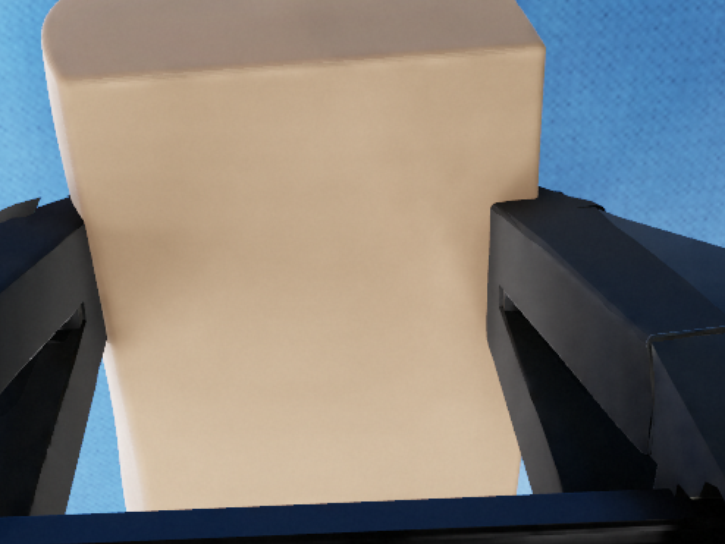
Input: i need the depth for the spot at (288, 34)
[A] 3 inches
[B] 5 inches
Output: [B] 5 inches
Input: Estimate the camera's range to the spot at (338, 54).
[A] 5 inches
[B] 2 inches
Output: [A] 5 inches
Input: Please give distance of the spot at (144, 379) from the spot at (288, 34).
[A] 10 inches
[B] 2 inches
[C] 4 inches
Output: [B] 2 inches
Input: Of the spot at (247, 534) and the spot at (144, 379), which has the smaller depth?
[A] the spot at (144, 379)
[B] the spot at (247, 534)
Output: [B] the spot at (247, 534)
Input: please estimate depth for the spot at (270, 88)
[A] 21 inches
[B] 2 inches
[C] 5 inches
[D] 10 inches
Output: [C] 5 inches
